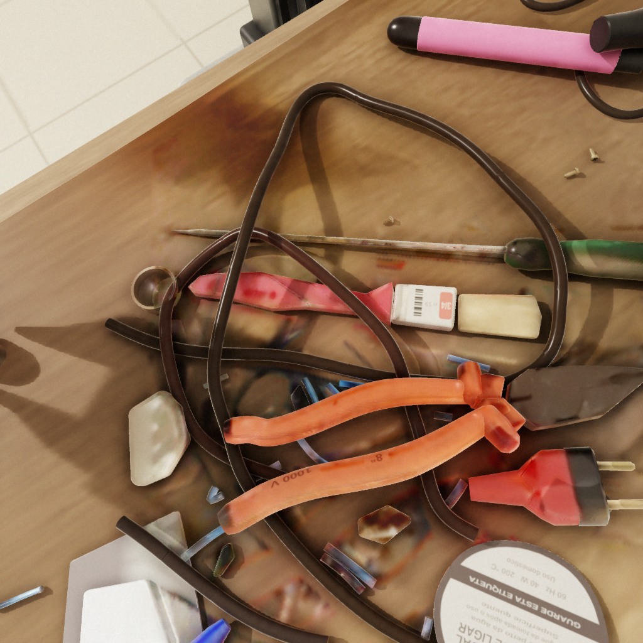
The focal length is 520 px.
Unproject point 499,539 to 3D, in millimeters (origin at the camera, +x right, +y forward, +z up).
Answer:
(84, 244, -103)

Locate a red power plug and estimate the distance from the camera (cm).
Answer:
(540, 488), 23.0 cm

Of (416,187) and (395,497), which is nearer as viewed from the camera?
(395,497)

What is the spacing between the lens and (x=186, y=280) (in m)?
0.295

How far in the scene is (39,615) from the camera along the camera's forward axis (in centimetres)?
25.3

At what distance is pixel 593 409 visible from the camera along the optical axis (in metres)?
0.244

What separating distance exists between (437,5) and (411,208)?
152 mm

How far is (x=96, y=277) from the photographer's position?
12.04 inches

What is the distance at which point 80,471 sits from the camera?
272 mm

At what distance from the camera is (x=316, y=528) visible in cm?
25.3

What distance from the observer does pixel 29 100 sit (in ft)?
4.326

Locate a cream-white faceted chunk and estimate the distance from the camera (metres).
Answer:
(170, 434), 0.263 metres

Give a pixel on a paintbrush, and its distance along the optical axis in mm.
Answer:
(437,299), 272 mm

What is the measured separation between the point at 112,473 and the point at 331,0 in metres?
0.439

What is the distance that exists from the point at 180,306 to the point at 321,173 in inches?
4.56

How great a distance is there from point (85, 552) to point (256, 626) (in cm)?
9.5

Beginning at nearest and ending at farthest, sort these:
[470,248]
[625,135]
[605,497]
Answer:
[605,497], [470,248], [625,135]

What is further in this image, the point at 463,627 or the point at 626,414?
the point at 626,414

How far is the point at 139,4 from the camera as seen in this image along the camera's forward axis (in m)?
1.383

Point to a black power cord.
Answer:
[212, 351]

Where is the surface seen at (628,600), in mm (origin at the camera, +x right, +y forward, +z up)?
(138, 232, -126)
